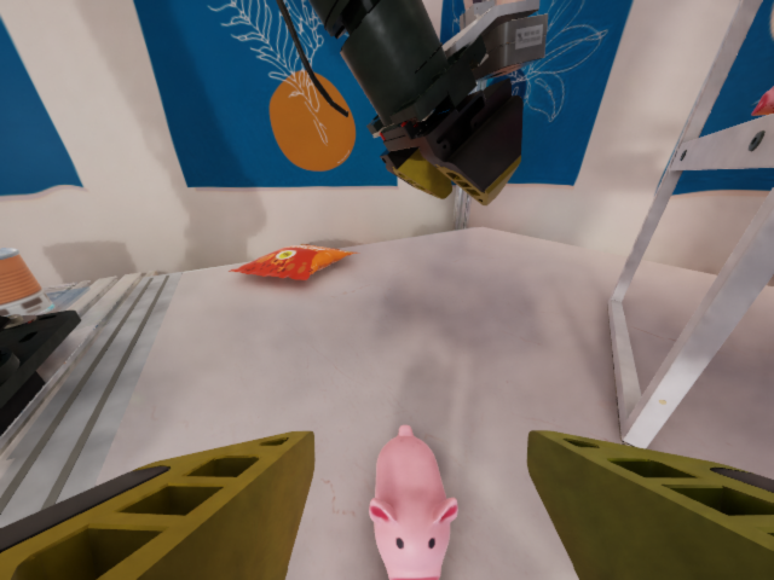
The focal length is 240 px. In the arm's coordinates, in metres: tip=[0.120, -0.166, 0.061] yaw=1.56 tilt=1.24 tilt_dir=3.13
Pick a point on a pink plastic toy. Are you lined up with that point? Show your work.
Pink plastic toy: at (406, 494)
Spot straight below the gripper: (410, 517)
Error right in the image ≈ 0.000 m
Error up in the image ≈ 0.007 m
Image right, in the arm's axes = (cos(yaw), sin(yaw)) = (cos(1.56), sin(1.56)) = (0.011, 1.000)
Image up, in the arm's axes = (-sin(yaw), cos(yaw)) = (-1.000, 0.011)
Move = error right * image right + error up * image up = 0.000 * (0.011, 1.000) + 0.007 * (-1.000, 0.011) = (-0.007, 0.000) m
New position = tip + move = (0.120, -0.166) + (-0.007, 0.000) = (0.113, -0.166) m
Length of the move = sqrt((-0.007)^2 + 0.000^2) = 0.007 m
Lined up (within 0.02 m)? 0.007 < 0.02, so yes
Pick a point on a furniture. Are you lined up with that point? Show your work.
Furniture: at (729, 309)
Spot straight below the gripper: (410, 517)
Error right in the image ≈ 0.134 m
Error up in the image ≈ 0.041 m
Image right, in the arm's axes = (cos(yaw), sin(yaw)) = (cos(1.56), sin(1.56)) = (0.011, 1.000)
Image up, in the arm's axes = (-sin(yaw), cos(yaw)) = (-1.000, 0.011)
Move = error right * image right + error up * image up = 0.134 * (0.011, 1.000) + 0.041 * (-1.000, 0.011) = (-0.040, 0.134) m
New position = tip + move = (0.120, -0.166) + (-0.040, 0.134) = (0.080, -0.032) m
Length of the move = sqrt((-0.040)^2 + 0.134^2) = 0.140 m
Lined up (within 0.02 m)? 0.140 >= 0.02, so no
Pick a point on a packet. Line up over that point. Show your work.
Packet: at (306, 256)
Spot straight below the gripper: (410, 517)
Error right in the image ≈ -0.129 m
Error up in the image ≈ 0.312 m
Image right, in the arm's axes = (cos(yaw), sin(yaw)) = (cos(1.56), sin(1.56)) = (0.011, 1.000)
Image up, in the arm's axes = (-sin(yaw), cos(yaw)) = (-1.000, 0.011)
Move = error right * image right + error up * image up = -0.129 * (0.011, 1.000) + 0.312 * (-1.000, 0.011) = (-0.313, -0.126) m
New position = tip + move = (0.120, -0.166) + (-0.313, -0.126) = (-0.193, -0.292) m
Length of the move = sqrt((-0.313)^2 + (-0.126)^2) = 0.337 m
Lined up already (within 0.02 m)? 0.337 >= 0.02, so no
